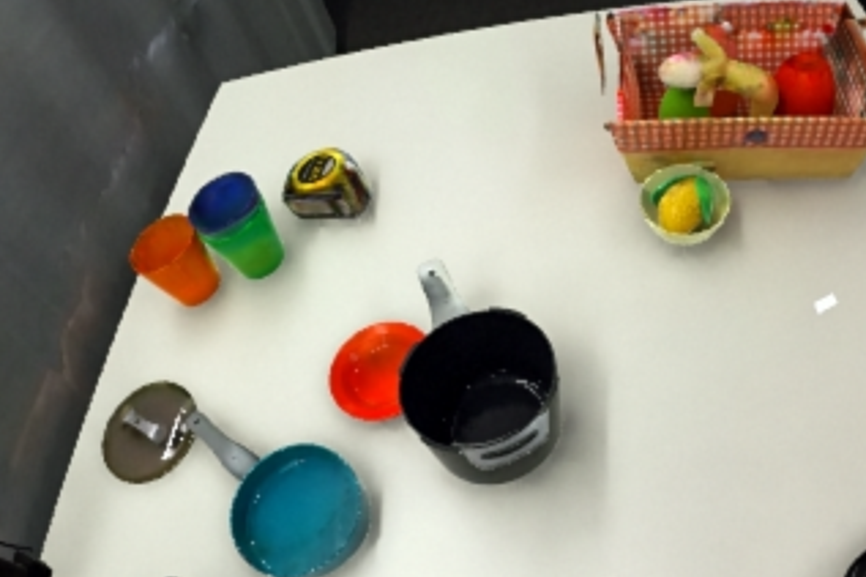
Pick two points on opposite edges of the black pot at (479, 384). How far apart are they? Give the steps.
True span ~ 12.1 cm
Opposite edges: (398, 371), (556, 371)
Span in pixels = 556 - 398 = 158 px
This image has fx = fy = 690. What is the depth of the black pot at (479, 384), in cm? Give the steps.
Depth = focal length * true span / span in pixels = 690 * 12.1 / 158 = 52.8 cm
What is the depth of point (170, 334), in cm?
72.9
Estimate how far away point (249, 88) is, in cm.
97.7
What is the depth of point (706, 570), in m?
0.408
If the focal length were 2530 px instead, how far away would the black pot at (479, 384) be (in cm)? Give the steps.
Depth = focal length * true span / span in pixels = 2530 * 12.1 / 158 = 193.8 cm
